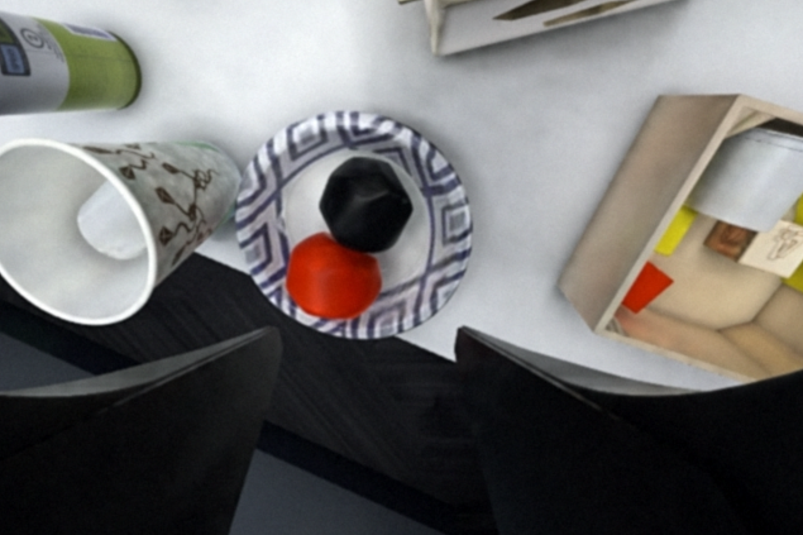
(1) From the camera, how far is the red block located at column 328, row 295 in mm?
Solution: roughly 219 millimeters
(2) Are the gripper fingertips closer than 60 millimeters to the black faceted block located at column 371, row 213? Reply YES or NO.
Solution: NO
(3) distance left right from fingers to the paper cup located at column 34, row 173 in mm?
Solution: left by 166 millimeters
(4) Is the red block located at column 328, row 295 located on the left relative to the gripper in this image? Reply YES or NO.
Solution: YES
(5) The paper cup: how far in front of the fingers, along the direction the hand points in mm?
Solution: roughly 88 millimeters
